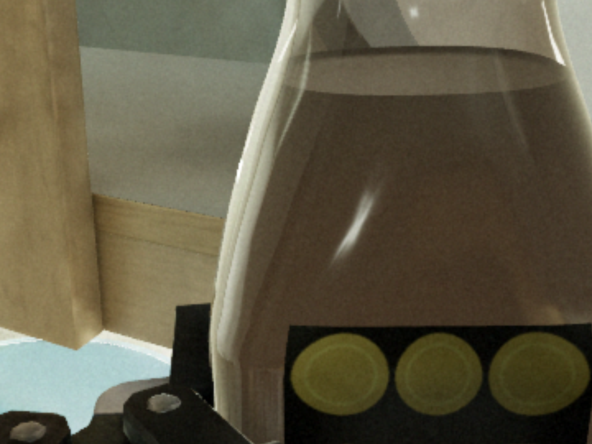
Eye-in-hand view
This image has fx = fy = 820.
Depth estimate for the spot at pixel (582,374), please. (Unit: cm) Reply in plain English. Relative to the camera, the spot at pixel (582,374) sits at a depth of 11.4 cm.
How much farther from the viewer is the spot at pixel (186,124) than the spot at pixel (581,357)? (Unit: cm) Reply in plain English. With the spot at pixel (581,357) set to zero depth, the spot at pixel (186,124) sits at 32.5 cm.
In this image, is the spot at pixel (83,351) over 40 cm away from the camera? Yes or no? yes
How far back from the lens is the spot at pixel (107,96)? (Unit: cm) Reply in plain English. The camera sees the spot at pixel (107,96) at a depth of 49.6 cm.
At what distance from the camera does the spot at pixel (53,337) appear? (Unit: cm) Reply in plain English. In camera coordinates, the spot at pixel (53,337) has a depth of 34.9 cm.
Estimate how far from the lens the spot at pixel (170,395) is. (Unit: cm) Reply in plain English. Looking through the camera, the spot at pixel (170,395) is about 11.7 cm away.
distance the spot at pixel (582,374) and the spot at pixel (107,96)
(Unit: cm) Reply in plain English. Going straight from the spot at pixel (582,374) to the spot at pixel (107,96) covers 42.3 cm.
